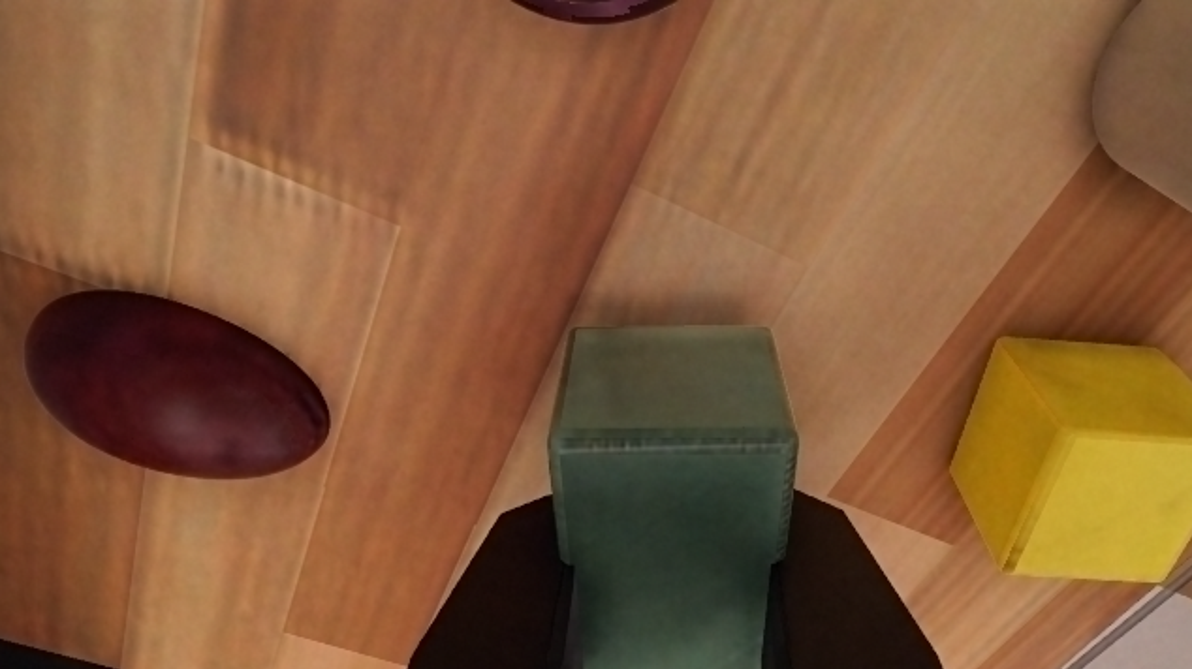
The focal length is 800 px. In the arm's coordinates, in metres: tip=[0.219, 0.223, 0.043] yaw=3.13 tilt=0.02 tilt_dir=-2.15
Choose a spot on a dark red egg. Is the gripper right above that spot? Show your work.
Dark red egg: at (156, 356)
Where the gripper would land: (667, 427)
Gap right in the image ~ -0.080 m
Gap up in the image ~ 0.021 m
Image right, in the arm's axes = (cos(yaw), sin(yaw)) = (cos(3.13), sin(3.13)) = (-1.000, 0.012)
Image up, in the arm's axes = (-sin(yaw), cos(yaw)) = (-0.012, -1.000)
Move = gap right * image right + gap up * image up = -0.080 * (-1.000, 0.012) + 0.021 * (-0.012, -1.000) = (0.080, -0.022) m
New position = tip + move = (0.219, 0.223) + (0.080, -0.022) = (0.299, 0.201) m
Length of the move = sqrt(0.080**2 + (-0.022)**2) = 0.083 m
Lined up (within 0.02 m)? 0.083 >= 0.02, so no
